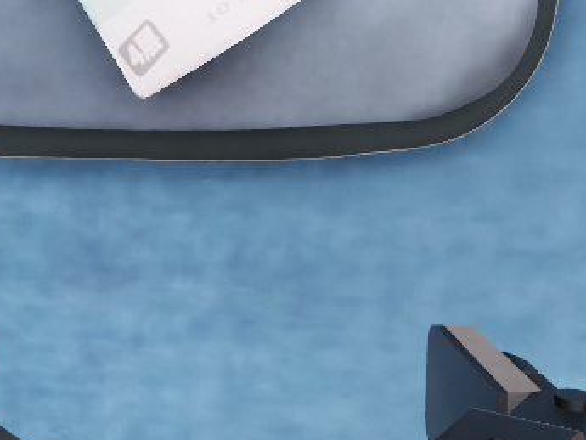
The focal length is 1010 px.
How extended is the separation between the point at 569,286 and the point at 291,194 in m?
0.07

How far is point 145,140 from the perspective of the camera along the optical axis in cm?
24.6

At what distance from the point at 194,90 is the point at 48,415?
0.10 m

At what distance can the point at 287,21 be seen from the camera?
23.8 cm

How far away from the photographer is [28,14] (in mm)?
237

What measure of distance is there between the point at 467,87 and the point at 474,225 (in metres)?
0.04

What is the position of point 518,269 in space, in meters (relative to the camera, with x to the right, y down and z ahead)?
(0.056, 0.012, 0.262)

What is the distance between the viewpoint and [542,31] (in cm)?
23.9

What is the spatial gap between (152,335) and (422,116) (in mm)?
91

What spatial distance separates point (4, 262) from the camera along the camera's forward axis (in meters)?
0.26

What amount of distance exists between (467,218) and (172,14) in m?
0.09

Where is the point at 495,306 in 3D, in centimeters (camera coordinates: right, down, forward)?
(5.1, 2.2, 26.5)

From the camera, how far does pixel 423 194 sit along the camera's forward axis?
25.7 cm

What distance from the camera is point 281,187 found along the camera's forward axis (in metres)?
0.26

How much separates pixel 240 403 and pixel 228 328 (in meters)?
0.02

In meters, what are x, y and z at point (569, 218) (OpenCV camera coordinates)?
(0.067, -0.001, 0.259)

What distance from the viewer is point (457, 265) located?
0.860ft

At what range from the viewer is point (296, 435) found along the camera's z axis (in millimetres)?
277

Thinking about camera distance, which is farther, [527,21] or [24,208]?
[24,208]
